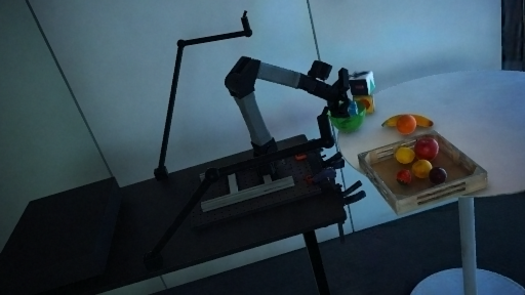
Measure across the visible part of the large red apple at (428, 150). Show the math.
Actual span ≈ 7.4 cm
Edges: (414, 150), (438, 150)
Span in pixels = 438 - 414 = 24 px
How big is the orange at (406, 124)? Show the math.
Actual span ≈ 7.1 cm
Edges: (406, 114), (406, 134)
Span in pixels = 134 - 114 = 20 px
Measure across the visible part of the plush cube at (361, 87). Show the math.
Actual span ≈ 9.9 cm
Edges: (361, 71), (361, 96)
Span in pixels = 96 - 71 = 25 px
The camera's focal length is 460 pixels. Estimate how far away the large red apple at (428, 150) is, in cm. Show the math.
Depth = focal length * actual span / span in pixels = 460 * 7.4 / 24 = 141.8 cm
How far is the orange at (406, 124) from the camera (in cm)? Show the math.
Depth = focal length * actual span / span in pixels = 460 * 7.1 / 20 = 163.3 cm
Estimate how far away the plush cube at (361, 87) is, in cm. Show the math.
Depth = focal length * actual span / span in pixels = 460 * 9.9 / 25 = 182.2 cm
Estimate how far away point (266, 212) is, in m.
1.539
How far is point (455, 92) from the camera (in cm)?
190.2
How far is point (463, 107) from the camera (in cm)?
178.5
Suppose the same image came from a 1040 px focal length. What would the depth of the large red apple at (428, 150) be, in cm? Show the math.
Depth = focal length * actual span / span in pixels = 1040 * 7.4 / 24 = 320.7 cm
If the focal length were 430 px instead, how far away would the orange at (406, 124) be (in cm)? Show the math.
Depth = focal length * actual span / span in pixels = 430 * 7.1 / 20 = 152.7 cm
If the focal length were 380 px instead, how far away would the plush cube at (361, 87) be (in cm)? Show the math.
Depth = focal length * actual span / span in pixels = 380 * 9.9 / 25 = 150.5 cm
